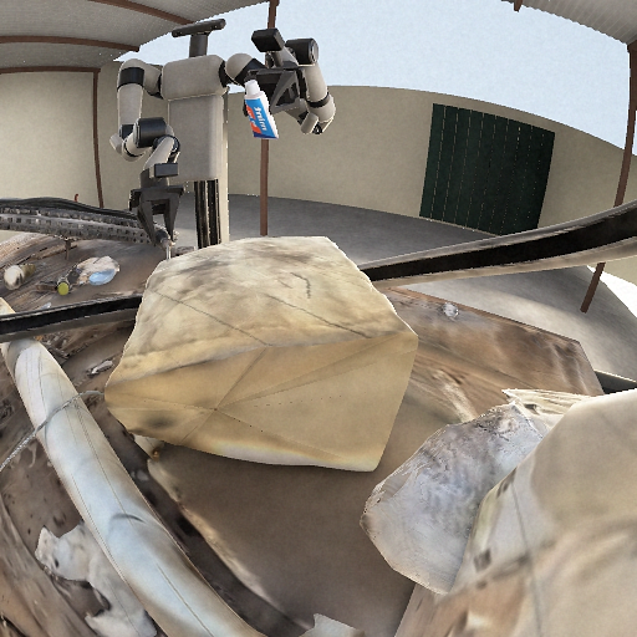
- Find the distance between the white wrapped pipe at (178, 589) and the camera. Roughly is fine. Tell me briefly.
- Estimated at 10 centimeters.
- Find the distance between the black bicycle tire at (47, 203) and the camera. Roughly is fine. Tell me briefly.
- Estimated at 39 centimeters.
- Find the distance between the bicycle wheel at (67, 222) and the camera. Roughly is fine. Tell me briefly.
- Estimated at 42 centimeters.
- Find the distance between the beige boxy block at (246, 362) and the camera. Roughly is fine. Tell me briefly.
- Estimated at 16 centimeters.
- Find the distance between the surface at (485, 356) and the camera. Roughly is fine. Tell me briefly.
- Estimated at 38 centimeters.
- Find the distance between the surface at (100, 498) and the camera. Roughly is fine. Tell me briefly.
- Estimated at 14 centimeters.
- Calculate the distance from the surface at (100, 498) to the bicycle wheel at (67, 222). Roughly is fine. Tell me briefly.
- Around 51 centimeters.
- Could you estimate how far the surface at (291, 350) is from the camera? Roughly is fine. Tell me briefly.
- About 16 centimeters from the camera.
